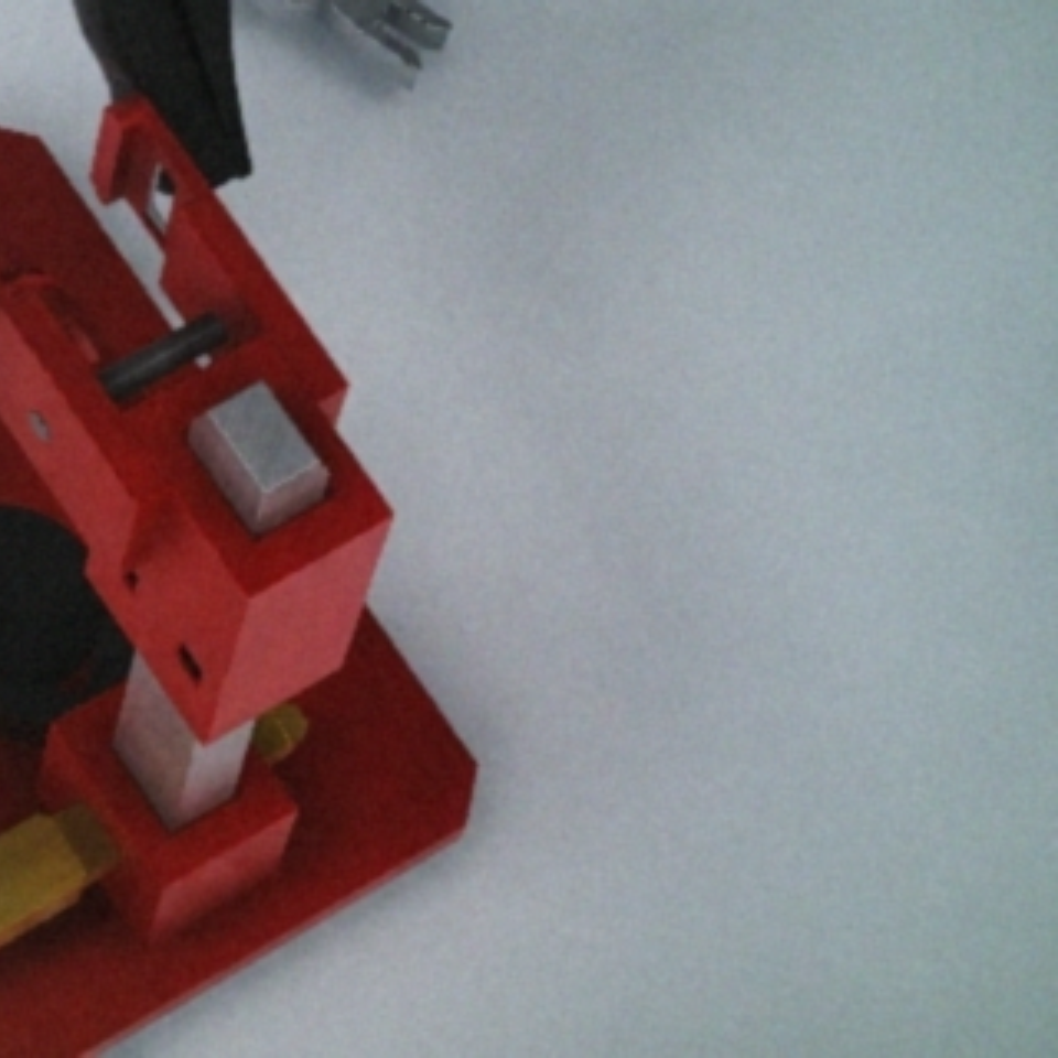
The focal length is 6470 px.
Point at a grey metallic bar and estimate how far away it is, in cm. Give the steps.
Location: (233, 454)
Edges: (221, 403), (297, 513)
Size in pixels = √((297 - 221)² + (513 - 403)²) = 134 px
True size ≈ 2.2 cm
Depth = focal length · true size / size in pixels = 6470 · 2.2 / 134 = 106.2 cm
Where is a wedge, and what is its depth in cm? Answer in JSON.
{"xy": [4, 877], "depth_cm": 118.6}
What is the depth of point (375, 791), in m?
1.225
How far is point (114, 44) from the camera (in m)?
1.085
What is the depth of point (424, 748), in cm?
123.0
